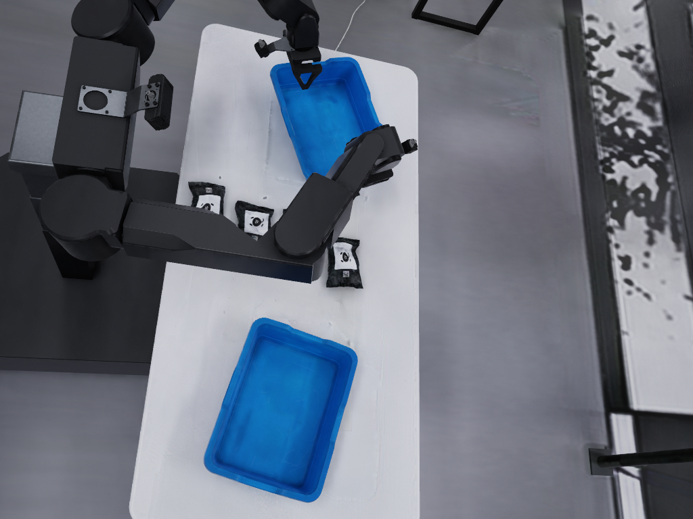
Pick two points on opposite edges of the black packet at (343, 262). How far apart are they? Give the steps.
Actual span ≈ 7.5 cm
Edge pixels: (327, 262), (359, 263)
Apparent span = √((359 − 327)² + (263 − 262)²) = 32 px
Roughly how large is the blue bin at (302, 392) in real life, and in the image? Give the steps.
Actual span ≈ 31.9 cm
Edge pixels: (257, 488), (309, 333)
Apparent span = √((309 − 257)² + (488 − 333)²) = 163 px
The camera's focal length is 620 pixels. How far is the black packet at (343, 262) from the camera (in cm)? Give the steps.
Distance from the camera = focal length × actual span / apparent span = 620 × 7.5 / 32 = 145.3 cm
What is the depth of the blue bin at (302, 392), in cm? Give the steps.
Distance from the camera = focal length × actual span / apparent span = 620 × 31.9 / 163 = 121.3 cm
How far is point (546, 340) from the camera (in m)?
2.406
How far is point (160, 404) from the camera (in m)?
1.235
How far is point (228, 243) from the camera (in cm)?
102.3
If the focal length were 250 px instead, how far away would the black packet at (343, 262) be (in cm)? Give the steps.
Distance from the camera = focal length × actual span / apparent span = 250 × 7.5 / 32 = 58.6 cm
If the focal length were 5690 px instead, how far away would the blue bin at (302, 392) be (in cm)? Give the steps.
Distance from the camera = focal length × actual span / apparent span = 5690 × 31.9 / 163 = 1113.6 cm
